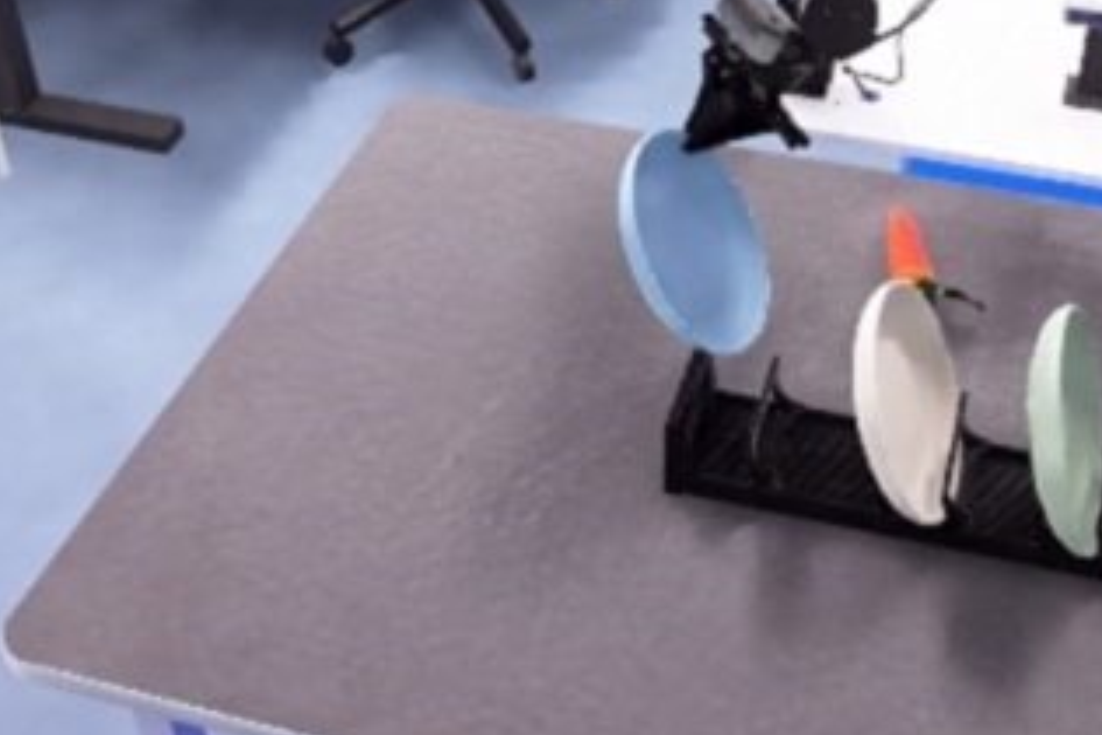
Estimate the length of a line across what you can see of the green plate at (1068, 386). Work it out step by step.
True size ≈ 18.1 cm
Edge pixels: (1067, 308), (1067, 545)
Apparent size = 545 - 308 = 237 px
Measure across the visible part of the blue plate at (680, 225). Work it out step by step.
True size ≈ 19.8 cm
Edge pixels: (655, 129), (729, 352)
Apparent size = sqrt((729 - 655)^2 + (352 - 129)^2) = 235 px
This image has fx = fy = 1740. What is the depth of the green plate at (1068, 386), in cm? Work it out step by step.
Distance from the camera = focal length * true size / apparent size = 1740 * 18.1 / 237 = 132.9 cm
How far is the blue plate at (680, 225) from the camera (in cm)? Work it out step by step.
Distance from the camera = focal length * true size / apparent size = 1740 * 19.8 / 235 = 146.6 cm
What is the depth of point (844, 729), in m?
1.291
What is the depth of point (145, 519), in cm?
145.6
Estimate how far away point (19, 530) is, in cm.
245.3
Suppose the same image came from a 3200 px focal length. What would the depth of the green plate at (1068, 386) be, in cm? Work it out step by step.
Distance from the camera = focal length * true size / apparent size = 3200 * 18.1 / 237 = 244.4 cm
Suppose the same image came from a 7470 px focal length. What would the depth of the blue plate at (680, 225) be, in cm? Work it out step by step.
Distance from the camera = focal length * true size / apparent size = 7470 * 19.8 / 235 = 629.4 cm
